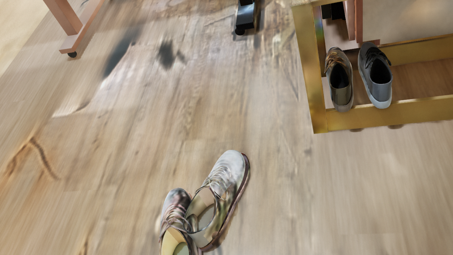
**Question:** What gripper opening do I need for the lace-up shoe at (229,166)?
**Answer:** 0.12m

